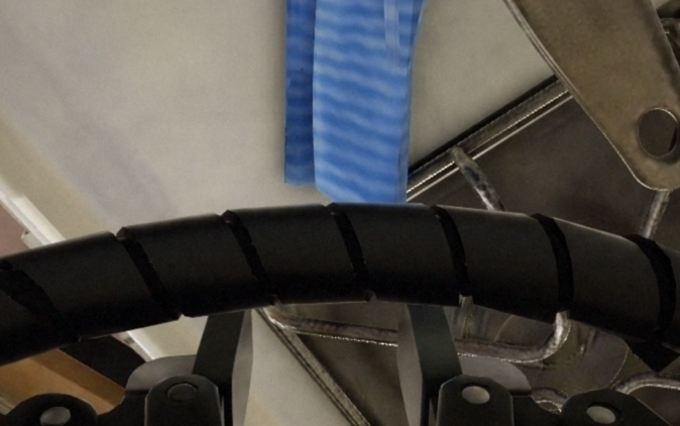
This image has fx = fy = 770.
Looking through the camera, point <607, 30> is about 7.6 inches away.
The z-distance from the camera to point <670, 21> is 12.2 inches.
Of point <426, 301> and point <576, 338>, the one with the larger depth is point <576, 338>.
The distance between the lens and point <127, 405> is 5.0 inches.
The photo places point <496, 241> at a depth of 3.3 inches.
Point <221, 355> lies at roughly 5.3 inches from the camera.
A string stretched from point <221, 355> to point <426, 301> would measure 2.4 inches.
